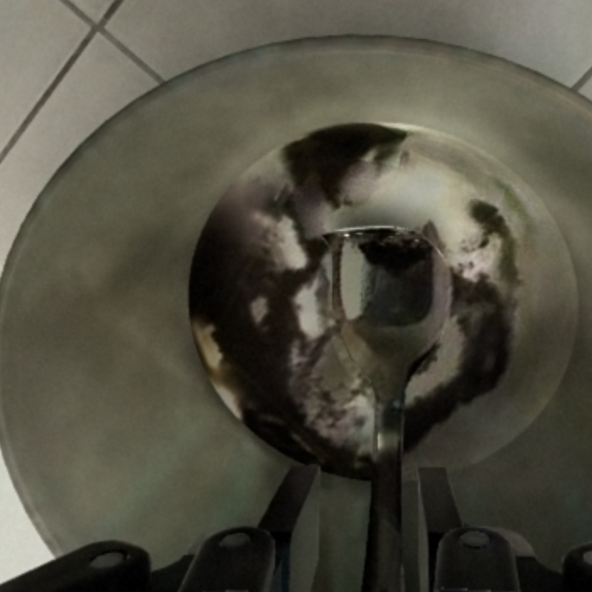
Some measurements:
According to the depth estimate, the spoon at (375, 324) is 148 mm from the camera.
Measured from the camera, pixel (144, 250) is 139 mm away.
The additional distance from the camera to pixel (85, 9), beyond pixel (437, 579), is 72 mm.
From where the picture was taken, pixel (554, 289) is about 150 mm away.
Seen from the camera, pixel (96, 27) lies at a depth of 156 mm.
